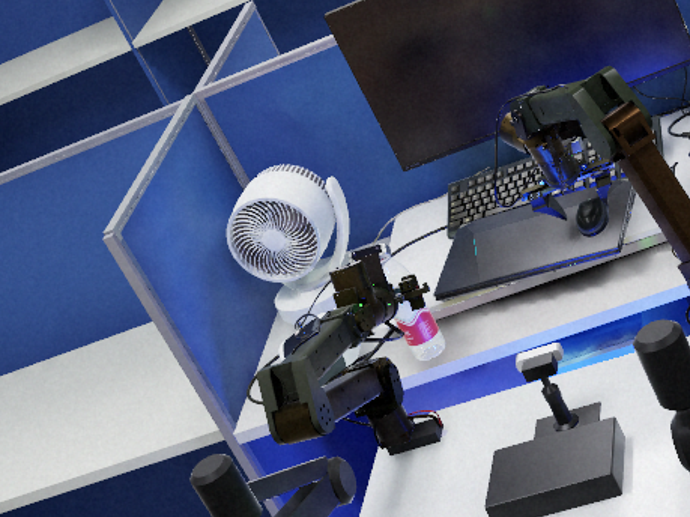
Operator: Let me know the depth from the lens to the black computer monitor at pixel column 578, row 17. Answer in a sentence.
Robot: The camera is 9.4 ft from the black computer monitor at pixel column 578, row 17.
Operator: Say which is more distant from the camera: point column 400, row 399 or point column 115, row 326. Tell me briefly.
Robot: Probably point column 115, row 326.
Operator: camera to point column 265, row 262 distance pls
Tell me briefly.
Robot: Around 10.3 ft.
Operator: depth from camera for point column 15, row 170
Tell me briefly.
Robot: Looks like 11.1 ft.
